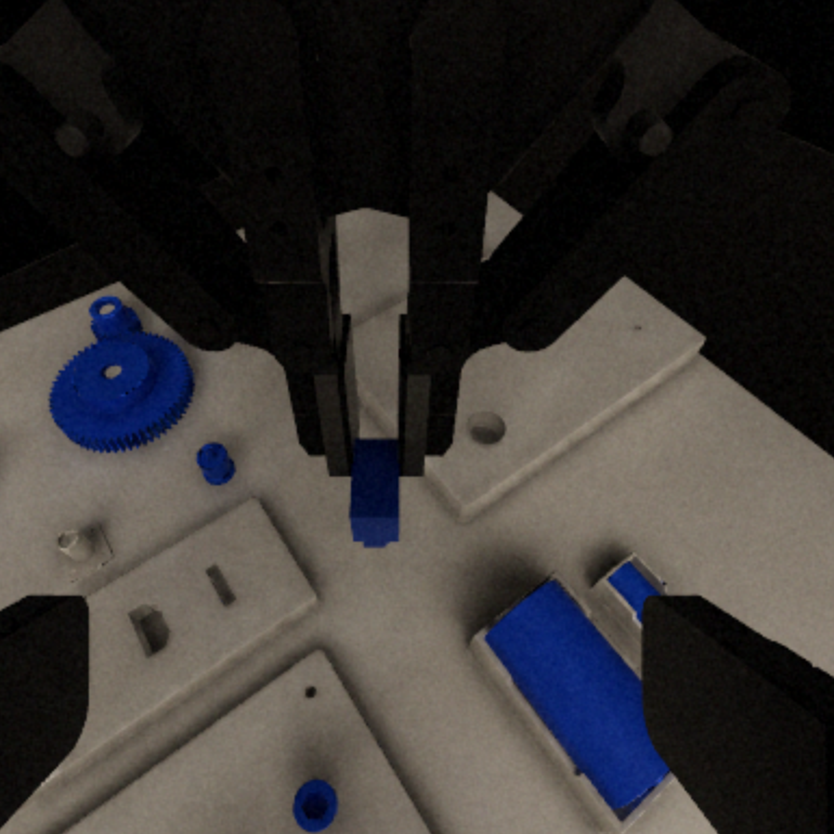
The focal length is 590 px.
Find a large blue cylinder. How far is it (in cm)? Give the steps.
Pixel: (592, 728)
Opposite edges: (546, 725), (628, 663)
Apparent size = sqrt((628 - 546)^2 + (725 - 663)^2) = 103 px
True size: about 3.2 cm
Depth = focal length * true size / apparent size = 590 * 3.2 / 103 = 18.3 cm
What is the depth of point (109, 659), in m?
0.20
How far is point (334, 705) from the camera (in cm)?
19.7
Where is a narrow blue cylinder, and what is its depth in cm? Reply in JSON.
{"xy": [635, 590], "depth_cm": 21.2}
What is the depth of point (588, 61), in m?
0.08
